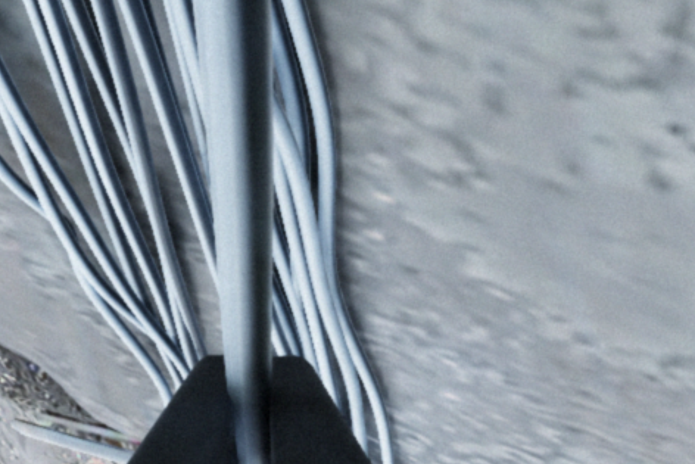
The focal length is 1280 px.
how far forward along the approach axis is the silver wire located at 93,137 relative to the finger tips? 14.0 centimetres
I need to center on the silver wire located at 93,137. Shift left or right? left
